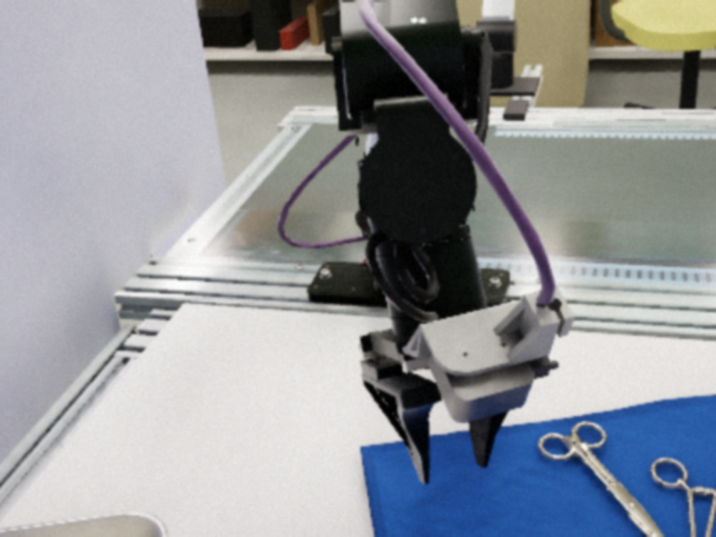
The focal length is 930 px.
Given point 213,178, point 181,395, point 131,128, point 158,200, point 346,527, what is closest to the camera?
point 346,527

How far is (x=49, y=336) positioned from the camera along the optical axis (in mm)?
888

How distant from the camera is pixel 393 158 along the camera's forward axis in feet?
1.464

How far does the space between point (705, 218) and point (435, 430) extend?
462 mm

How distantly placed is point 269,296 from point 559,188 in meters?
0.394

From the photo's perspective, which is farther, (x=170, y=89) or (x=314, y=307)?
(x=170, y=89)

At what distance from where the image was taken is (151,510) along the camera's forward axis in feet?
2.284

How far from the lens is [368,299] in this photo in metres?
0.924

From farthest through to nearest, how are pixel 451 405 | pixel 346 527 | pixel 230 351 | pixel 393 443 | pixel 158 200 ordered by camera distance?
pixel 158 200 → pixel 230 351 → pixel 393 443 → pixel 346 527 → pixel 451 405

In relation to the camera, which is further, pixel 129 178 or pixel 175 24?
pixel 175 24

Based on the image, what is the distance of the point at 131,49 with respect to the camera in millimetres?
1005

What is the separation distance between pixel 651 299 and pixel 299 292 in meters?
0.352

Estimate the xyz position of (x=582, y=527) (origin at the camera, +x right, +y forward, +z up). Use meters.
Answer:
(0.155, 0.639, -0.179)

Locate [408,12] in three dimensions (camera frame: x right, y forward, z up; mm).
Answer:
(28, 522, 144)

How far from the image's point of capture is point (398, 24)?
1.697 ft

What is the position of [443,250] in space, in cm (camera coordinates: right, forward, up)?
(4.8, 51.9, 1.0)

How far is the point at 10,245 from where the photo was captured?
826 millimetres

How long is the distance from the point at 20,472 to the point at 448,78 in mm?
497

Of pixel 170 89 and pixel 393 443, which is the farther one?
pixel 170 89

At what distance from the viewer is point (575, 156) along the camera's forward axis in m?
1.211

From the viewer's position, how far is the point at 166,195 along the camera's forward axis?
1099 mm

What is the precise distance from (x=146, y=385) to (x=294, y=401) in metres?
0.143

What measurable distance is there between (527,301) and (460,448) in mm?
308
